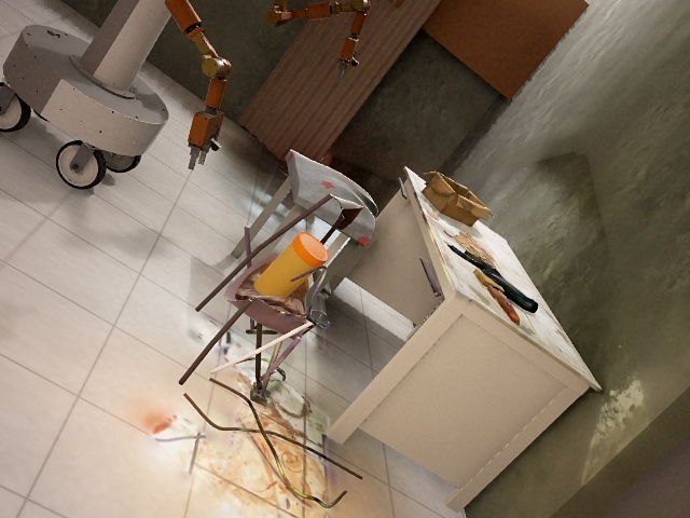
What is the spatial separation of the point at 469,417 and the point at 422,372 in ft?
0.762

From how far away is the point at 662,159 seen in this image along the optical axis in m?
2.635

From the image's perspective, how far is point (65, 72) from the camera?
2.274 m

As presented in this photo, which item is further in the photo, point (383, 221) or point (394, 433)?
point (383, 221)

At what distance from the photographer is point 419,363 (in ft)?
7.107

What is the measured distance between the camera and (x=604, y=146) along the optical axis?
303.6 cm

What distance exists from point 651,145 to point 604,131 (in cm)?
38.6

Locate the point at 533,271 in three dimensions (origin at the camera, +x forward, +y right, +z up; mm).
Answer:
(2950, 782, -52)

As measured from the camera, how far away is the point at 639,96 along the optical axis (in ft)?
9.905

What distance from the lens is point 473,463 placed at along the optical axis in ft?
7.650

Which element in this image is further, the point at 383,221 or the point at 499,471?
the point at 383,221

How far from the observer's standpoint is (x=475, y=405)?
2.237 metres

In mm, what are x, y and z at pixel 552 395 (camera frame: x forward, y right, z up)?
(2231, 653, -429)

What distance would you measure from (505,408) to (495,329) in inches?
11.75

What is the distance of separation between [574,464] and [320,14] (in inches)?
73.84

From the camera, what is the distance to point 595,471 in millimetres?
2056

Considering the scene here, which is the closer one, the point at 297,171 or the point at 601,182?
the point at 297,171
